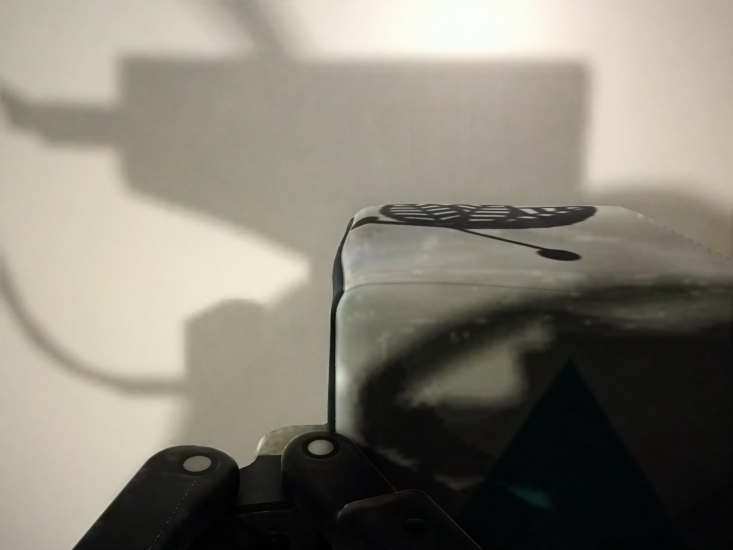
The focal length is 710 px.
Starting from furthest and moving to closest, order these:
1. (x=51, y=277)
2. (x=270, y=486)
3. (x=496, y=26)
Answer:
(x=51, y=277)
(x=496, y=26)
(x=270, y=486)

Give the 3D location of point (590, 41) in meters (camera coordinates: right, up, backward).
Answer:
(0.072, 0.074, -0.227)

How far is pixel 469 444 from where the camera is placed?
4.59 inches

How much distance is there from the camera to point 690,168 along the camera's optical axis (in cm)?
23.6

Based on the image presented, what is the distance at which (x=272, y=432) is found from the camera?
0.128 meters

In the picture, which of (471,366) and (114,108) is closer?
(471,366)

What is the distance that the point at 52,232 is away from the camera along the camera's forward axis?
0.817 ft

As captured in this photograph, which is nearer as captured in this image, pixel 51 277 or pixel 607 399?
pixel 607 399

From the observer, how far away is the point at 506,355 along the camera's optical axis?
11.3cm

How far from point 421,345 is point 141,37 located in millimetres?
169

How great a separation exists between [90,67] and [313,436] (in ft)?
0.566

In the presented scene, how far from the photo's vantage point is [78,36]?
23.2cm

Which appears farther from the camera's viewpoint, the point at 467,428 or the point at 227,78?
the point at 227,78

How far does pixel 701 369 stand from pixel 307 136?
0.157 m

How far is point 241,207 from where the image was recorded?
0.802 feet

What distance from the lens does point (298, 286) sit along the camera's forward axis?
0.251 metres

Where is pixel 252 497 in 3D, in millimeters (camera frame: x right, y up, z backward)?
(-17, -34, -108)

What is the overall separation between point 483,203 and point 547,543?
0.455ft

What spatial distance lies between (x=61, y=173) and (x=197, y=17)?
0.071m

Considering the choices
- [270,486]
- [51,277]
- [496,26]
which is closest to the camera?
[270,486]

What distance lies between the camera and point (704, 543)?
12.2 cm

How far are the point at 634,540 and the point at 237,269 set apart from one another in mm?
164

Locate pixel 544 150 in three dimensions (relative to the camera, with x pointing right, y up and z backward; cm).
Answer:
(5.9, 4.1, -23.6)
